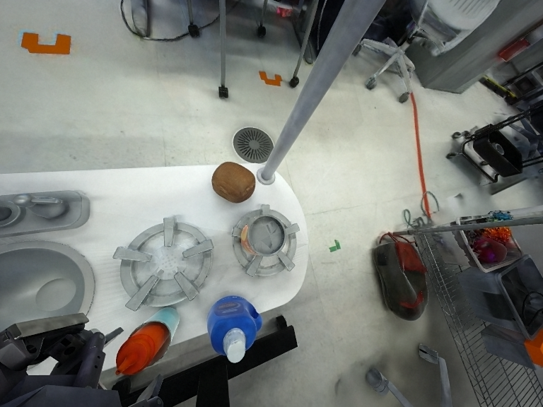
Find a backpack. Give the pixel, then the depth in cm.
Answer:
(399, 268), 80.2 cm

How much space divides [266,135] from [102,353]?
98.4cm

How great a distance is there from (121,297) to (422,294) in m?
1.174

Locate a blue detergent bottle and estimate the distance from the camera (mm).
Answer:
[240, 308], 236 mm

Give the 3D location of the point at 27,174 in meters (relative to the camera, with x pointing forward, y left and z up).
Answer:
(0.255, 0.378, 0.046)

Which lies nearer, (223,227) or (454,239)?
(223,227)

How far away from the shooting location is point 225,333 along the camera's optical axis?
190 mm

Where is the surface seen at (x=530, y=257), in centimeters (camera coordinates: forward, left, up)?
(86.2, -136.1, -28.4)

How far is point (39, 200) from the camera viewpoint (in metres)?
0.204

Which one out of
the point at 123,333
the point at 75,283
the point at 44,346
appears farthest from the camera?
the point at 75,283

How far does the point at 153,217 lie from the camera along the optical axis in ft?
0.948

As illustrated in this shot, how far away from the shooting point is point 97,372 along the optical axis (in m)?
0.109

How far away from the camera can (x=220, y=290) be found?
0.290 meters

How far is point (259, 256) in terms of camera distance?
0.988 ft

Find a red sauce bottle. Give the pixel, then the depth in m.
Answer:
(132, 353), 0.167 m

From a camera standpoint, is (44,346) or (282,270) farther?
(282,270)

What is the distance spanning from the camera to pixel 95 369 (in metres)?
0.109

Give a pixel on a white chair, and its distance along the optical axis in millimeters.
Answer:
[430,27], 1073 millimeters

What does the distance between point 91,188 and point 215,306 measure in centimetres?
28.4

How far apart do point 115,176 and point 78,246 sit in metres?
0.121

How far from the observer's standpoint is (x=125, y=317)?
0.800 feet
